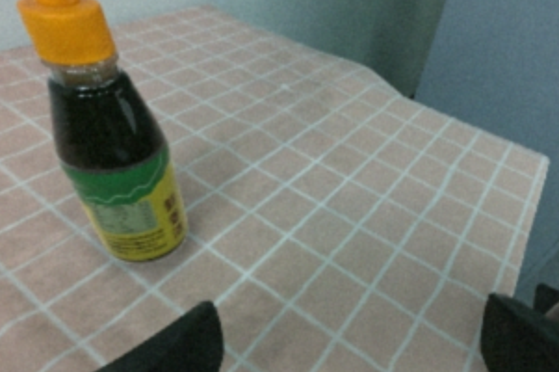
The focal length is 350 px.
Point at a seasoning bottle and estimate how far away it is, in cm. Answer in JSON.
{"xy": [114, 186], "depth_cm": 18.6}
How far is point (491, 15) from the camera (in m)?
0.65
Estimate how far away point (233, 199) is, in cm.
29.8
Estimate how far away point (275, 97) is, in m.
0.42
